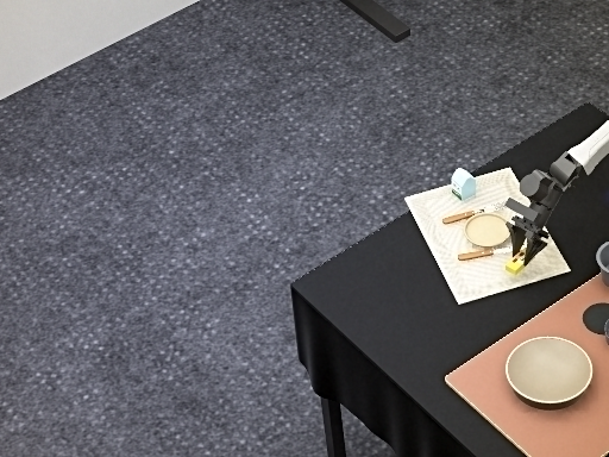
**Question:** Distance between the dish @ <552, 379> and the yellow block @ <514, 267> please
I need it in m. Format: JSON
**Answer:** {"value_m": 0.35}

**Question:** how about the fork @ <446, 220>, is it farther than 6.6 m from the camera
Format: JSON
**Answer:** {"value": false}

**Question:** Tell me the distance from the viewpoint to the knife @ <488, 252>. I need it in m. Format: JSON
**Answer:** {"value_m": 4.31}

**Question:** Which is closer: the surface at <577, 124>, the dish @ <552, 379>? Format: JSON
**Answer:** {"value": "dish @ <552, 379>"}

